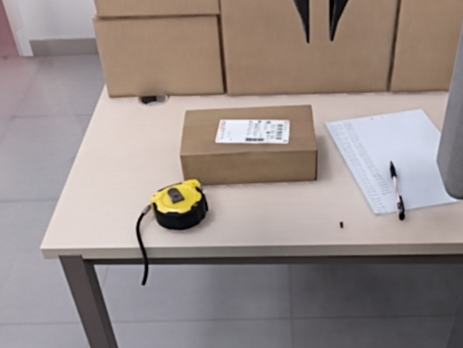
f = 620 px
Prompt: From end to end, how long is the brown shipping box at (215, 143) in inches? Roughly is fine.
Response: 9 inches

Prompt: What's the distance between the brown shipping box at (215, 143) and the yellow tape measure at (180, 209) in inches? Roughly is fine.
Response: 6 inches

